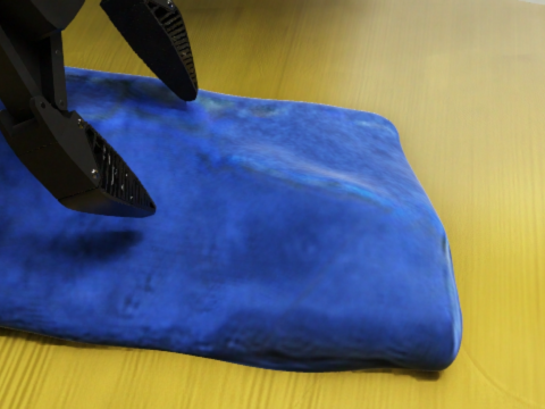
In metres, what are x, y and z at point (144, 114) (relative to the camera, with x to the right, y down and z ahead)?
(-0.079, -0.056, 0.504)

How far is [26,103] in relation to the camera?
0.37 m

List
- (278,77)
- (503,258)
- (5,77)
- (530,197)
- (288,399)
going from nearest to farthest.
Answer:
1. (5,77)
2. (288,399)
3. (503,258)
4. (530,197)
5. (278,77)

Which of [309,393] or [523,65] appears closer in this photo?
[309,393]

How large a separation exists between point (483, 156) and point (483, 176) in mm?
20

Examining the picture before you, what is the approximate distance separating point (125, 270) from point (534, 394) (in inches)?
9.14

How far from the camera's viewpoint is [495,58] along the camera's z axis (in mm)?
621

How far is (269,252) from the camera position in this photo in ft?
1.47

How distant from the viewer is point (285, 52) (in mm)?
609

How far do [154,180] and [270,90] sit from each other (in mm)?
143

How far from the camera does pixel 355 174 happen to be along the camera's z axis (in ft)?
1.59

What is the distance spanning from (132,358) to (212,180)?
4.36 inches

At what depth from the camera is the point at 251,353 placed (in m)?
0.43

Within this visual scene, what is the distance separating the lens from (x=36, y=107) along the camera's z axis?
0.36m

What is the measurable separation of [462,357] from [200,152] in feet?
0.64

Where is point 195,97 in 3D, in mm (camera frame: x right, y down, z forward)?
(-47, -66, 500)

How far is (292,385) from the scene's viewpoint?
42.8cm

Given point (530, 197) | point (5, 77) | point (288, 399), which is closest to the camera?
point (5, 77)

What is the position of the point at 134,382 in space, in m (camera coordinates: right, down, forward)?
(-0.072, 0.093, 0.424)

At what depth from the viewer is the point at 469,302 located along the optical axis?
47.0 cm

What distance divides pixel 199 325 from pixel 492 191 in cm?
22.0

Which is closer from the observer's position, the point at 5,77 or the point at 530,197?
the point at 5,77

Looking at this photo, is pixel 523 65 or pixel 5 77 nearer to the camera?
pixel 5 77
